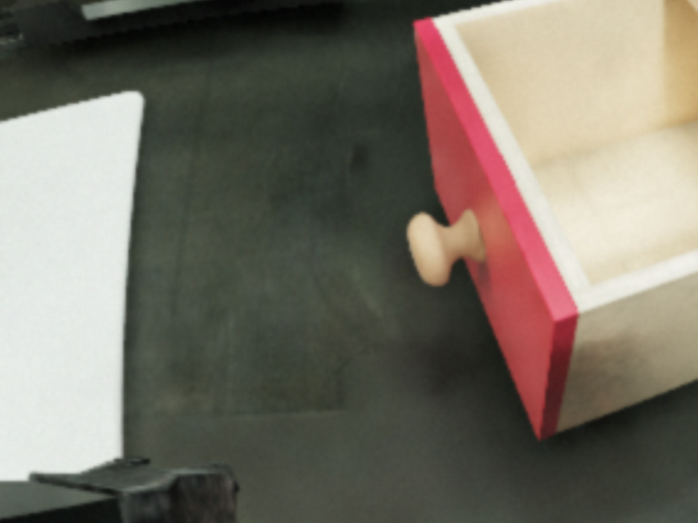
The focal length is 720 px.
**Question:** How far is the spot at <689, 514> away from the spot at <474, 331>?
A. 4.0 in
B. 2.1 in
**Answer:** A

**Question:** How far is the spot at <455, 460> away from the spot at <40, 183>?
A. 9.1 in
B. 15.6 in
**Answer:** A

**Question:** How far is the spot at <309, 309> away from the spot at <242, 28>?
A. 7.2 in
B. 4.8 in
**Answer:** A

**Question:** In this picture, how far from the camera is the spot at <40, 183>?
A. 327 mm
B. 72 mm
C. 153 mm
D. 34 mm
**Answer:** A

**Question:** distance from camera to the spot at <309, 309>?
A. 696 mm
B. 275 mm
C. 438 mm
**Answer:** B

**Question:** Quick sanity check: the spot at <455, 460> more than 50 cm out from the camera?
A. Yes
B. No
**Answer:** B

